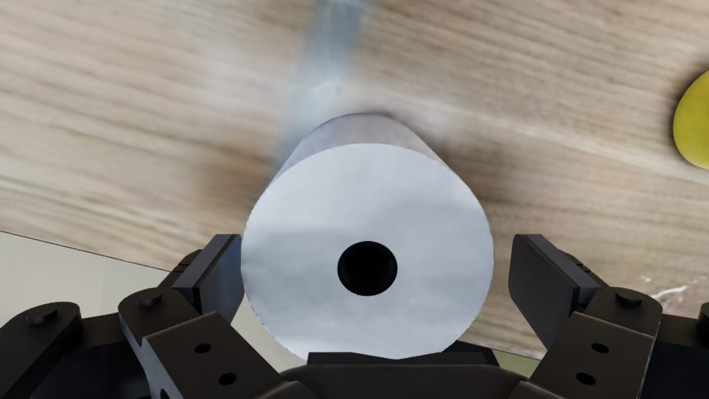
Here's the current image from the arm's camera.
The depth at the white paper roll at pixel (311, 244) is 4.5 in.
Taking the surface at (408, 314) as the reference, the surface at (110, 92) is farther away by 2.4 in.
The distance between the lens and the surface at (412, 237) is 4.5 in.
Out of the surface at (436, 277) and the surface at (133, 327), the one further from the camera is the surface at (436, 277).
The surface at (334, 93) is at a depth of 7.1 in.
